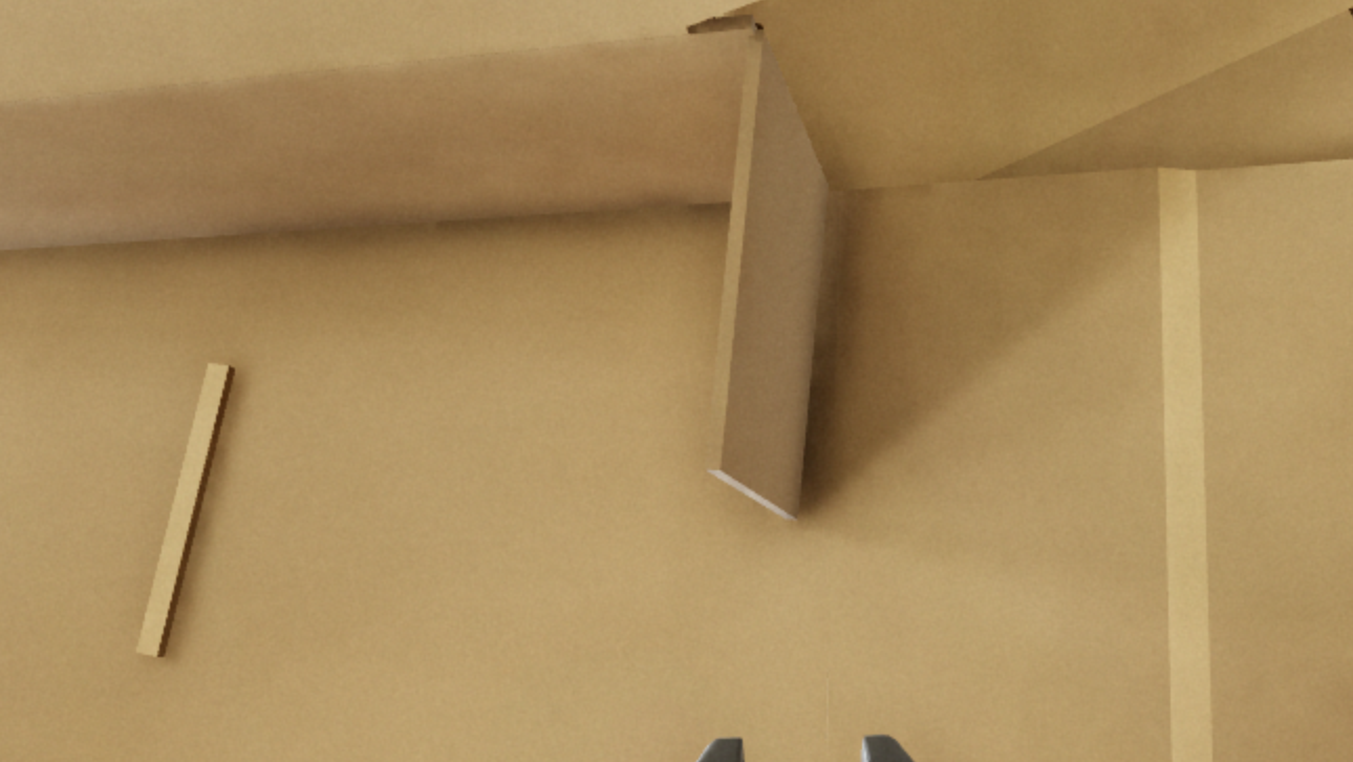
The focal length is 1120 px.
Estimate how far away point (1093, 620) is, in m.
0.160
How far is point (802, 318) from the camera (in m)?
0.164
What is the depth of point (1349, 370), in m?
0.157
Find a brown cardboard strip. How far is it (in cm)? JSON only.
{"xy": [158, 609], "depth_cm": 19.0}
